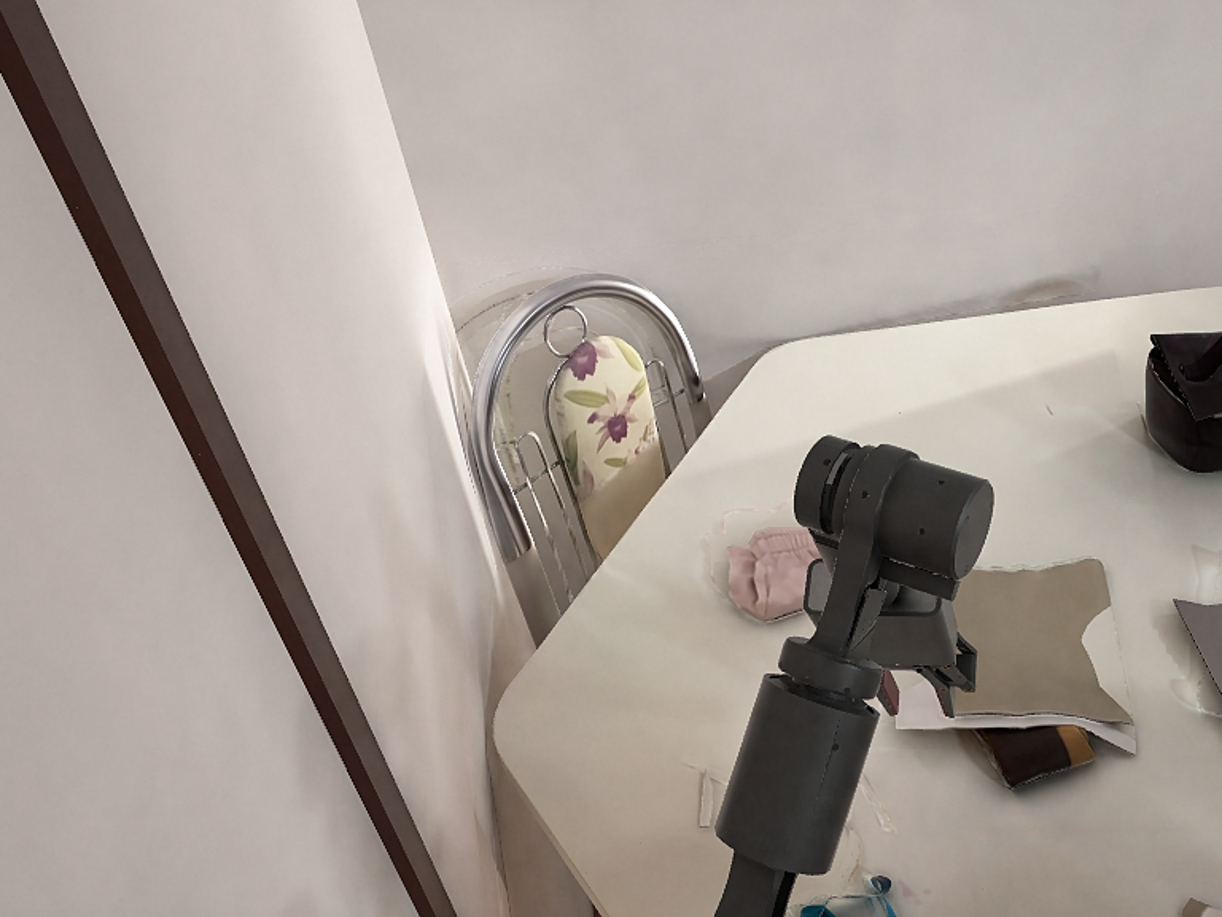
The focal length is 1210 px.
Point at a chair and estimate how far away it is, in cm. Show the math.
Position in the image: (599, 449)
Endpoints: (490, 525), (661, 300)
Span in pixels = sqrt((661 - 490)^2 + (525 - 300)^2) = 283 px
Physical span: about 35.8 cm
Depth = focal length * physical span / span in pixels = 1210 * 35.8 / 283 = 153.1 cm
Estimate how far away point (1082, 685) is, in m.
1.157
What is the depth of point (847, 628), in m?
0.689
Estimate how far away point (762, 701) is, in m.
0.692
